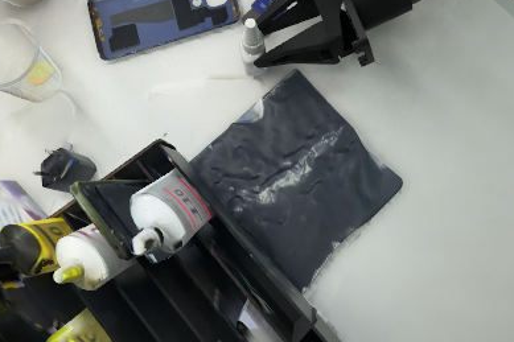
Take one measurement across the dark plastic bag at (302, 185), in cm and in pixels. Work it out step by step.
Actual size ≈ 16.0 cm
Opposite edges: (239, 117), (349, 234)
Apparent size = sqrt((349 - 239)^2 + (234 - 117)^2) = 161 px
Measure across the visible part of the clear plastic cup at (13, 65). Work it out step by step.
Actual size ≈ 6.8 cm
Opposite edges: (6, 92), (26, 23)
Apparent size = sqrt((26 - 6)^2 + (92 - 23)^2) = 72 px
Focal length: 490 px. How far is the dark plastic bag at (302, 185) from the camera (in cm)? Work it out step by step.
Depth = focal length * actual size / apparent size = 490 * 16.0 / 161 = 48.7 cm
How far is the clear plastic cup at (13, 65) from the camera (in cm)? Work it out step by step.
Depth = focal length * actual size / apparent size = 490 * 6.8 / 72 = 46.3 cm
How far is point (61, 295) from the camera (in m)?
0.395
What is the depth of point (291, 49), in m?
0.433
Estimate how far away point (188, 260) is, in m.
0.415
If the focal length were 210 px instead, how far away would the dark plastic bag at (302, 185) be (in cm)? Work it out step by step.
Depth = focal length * actual size / apparent size = 210 * 16.0 / 161 = 20.9 cm
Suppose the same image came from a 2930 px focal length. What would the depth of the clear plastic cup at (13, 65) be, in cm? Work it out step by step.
Depth = focal length * actual size / apparent size = 2930 * 6.8 / 72 = 276.7 cm
